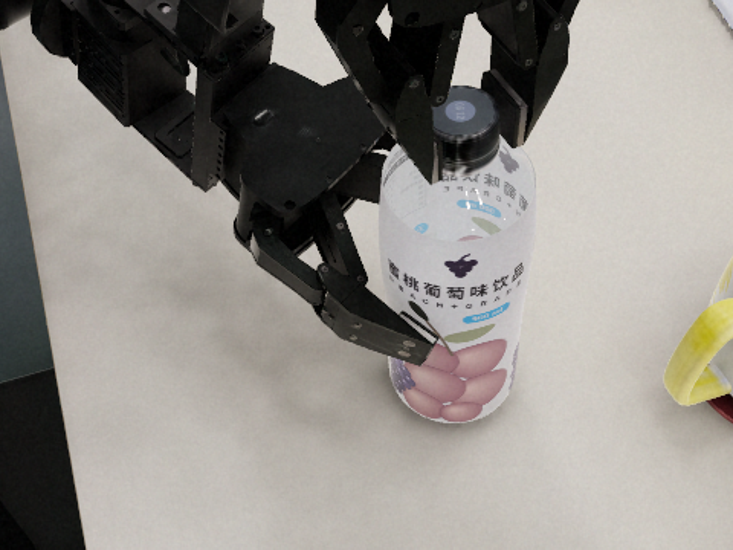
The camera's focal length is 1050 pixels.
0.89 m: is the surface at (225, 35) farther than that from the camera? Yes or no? No.
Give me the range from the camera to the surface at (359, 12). 0.330 m.
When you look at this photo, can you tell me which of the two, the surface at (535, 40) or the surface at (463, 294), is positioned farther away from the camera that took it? The surface at (463, 294).
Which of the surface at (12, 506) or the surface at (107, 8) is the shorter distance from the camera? The surface at (107, 8).
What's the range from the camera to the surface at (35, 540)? 1.053 m.
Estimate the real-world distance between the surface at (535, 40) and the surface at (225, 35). 0.152 m.
